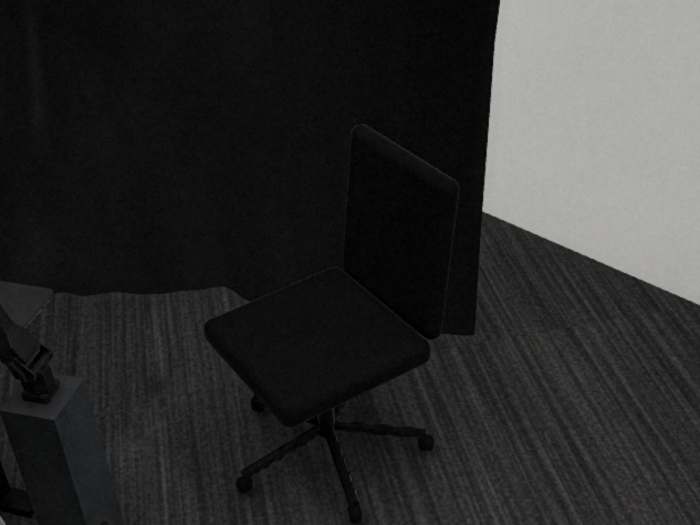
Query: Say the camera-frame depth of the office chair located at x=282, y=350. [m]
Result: 2.75 m.
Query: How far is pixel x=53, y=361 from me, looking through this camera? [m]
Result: 3.50 m.
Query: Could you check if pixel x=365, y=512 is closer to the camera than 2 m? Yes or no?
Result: No.
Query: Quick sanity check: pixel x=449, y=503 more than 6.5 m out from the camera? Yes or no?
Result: No.
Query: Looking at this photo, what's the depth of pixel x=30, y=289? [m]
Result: 2.58 m.
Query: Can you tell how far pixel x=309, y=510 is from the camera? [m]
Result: 2.90 m.
